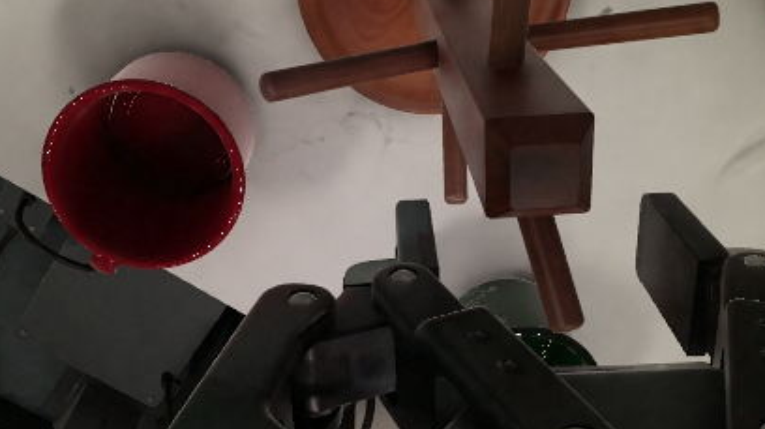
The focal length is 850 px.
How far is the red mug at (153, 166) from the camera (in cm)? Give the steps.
Actual span ≈ 11.8 cm
Endpoints: (61, 222), (250, 109)
Span in pixels = √((250 - 61)² + (222 - 109)²) = 220 px
Distance from the camera = focal length × actual span / span in pixels = 850 × 11.8 / 220 = 45.6 cm
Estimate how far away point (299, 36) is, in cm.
48.3
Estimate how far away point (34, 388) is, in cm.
110.7
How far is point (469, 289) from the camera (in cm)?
53.8
